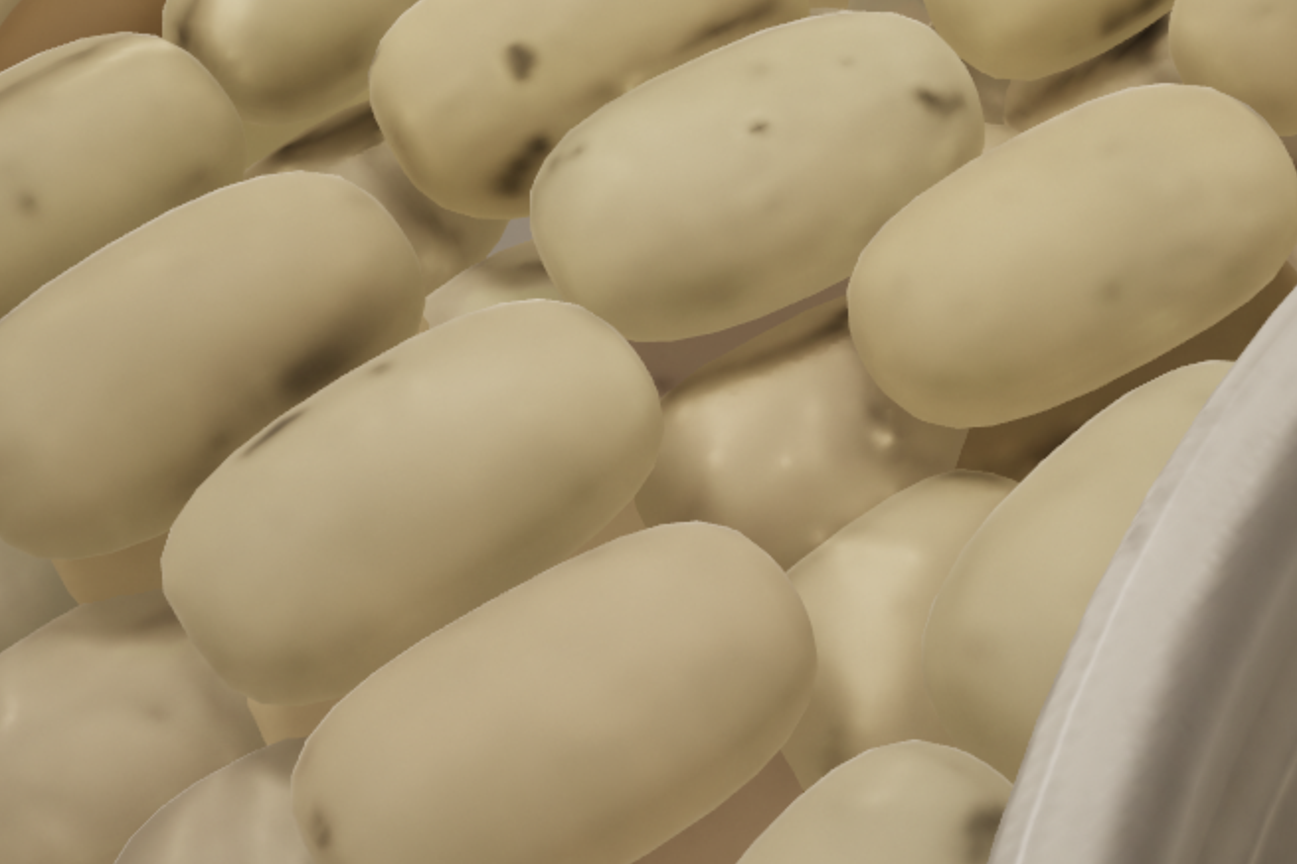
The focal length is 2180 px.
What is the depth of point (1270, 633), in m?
0.141
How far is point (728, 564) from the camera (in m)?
0.216
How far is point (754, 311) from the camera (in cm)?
24.6
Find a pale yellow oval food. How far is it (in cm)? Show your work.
Pixel: (649, 724)
Edges: (483, 605), (634, 861)
Size in the image = √((634 − 483)² + (861 − 605)²) = 297 px
Physical size ≈ 2.9 cm
Depth = focal length × physical size ÷ size in the image = 2180 × 2.9 ÷ 297 = 21.3 cm
